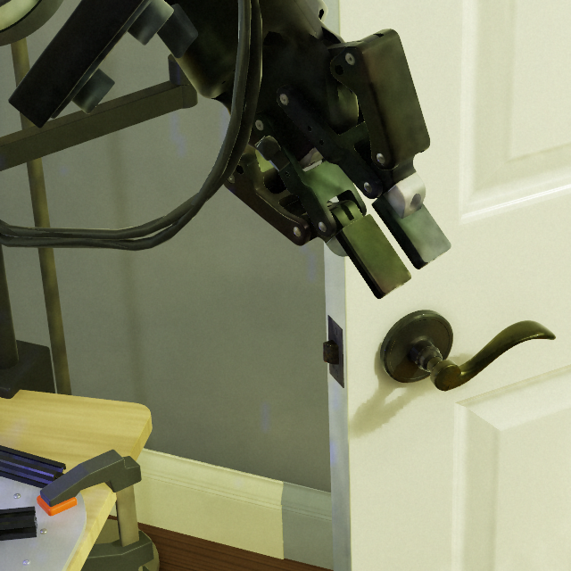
The standing lamp at [63, 366] is at a depth of 2.3 m.
From the camera's viewpoint, the farther of point [265, 232] and point [340, 70] is point [265, 232].
The range from the camera to point [212, 360] is 2.4 m.
Measured from the camera, point [64, 363] is 2.3 m away.
Looking at point [189, 240] and point [355, 55], what sits nearer the lens is point [355, 55].
